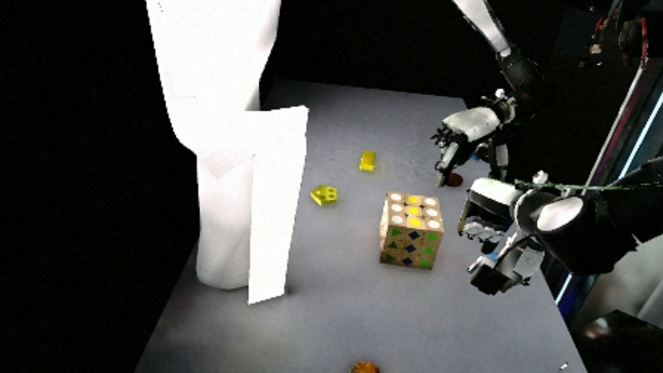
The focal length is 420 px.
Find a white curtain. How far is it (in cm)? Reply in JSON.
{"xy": [249, 59], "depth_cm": 86.5}
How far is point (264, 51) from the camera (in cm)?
89.8
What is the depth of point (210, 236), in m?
0.65
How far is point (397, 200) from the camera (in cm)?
71.7
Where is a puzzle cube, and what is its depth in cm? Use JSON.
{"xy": [416, 236], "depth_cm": 67.0}
